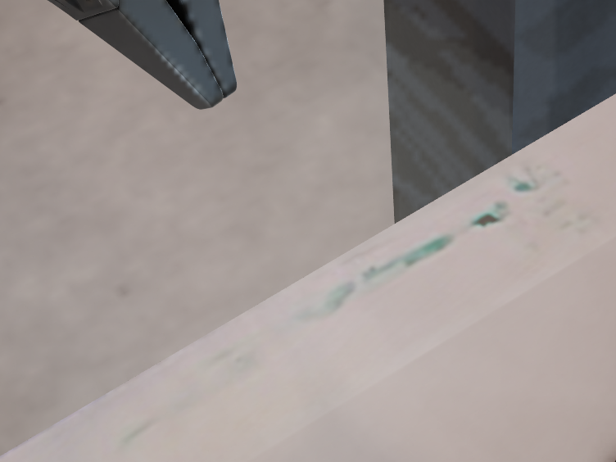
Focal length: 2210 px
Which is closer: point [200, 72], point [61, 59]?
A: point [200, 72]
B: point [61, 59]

A

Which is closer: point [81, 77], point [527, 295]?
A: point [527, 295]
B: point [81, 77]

A

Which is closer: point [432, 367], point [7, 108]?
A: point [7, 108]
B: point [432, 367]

B

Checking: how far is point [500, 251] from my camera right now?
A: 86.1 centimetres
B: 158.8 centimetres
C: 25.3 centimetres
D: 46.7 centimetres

A

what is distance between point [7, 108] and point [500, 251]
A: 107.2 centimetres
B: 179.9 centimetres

A

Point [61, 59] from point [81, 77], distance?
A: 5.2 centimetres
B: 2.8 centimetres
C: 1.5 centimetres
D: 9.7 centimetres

B

